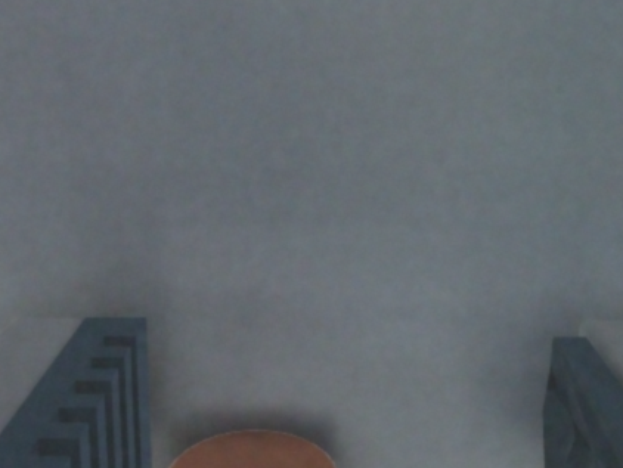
**Question:** How far back from the lens is the spot at pixel x=287, y=117, in inches?
**Answer:** 3.4

**Question:** I want to know how far the spot at pixel x=189, y=425 is from the camera. Measure in inches.
**Answer:** 3.8

**Question:** From the viewpoint of this shot, is the spot at pixel x=619, y=143 under 2in away? True or false?
**Answer:** false

**Question:** From where this photo was taken, how far away is the spot at pixel x=483, y=124, in inches?
**Answer:** 3.4

**Question:** depth of the spot at pixel x=241, y=303
Measure in inches.
**Answer:** 3.6

**Question:** Say the depth of the spot at pixel x=564, y=83. Measure in inches.
**Answer:** 3.3

**Question:** depth of the spot at pixel x=263, y=90
Measure in inches.
**Answer:** 3.4

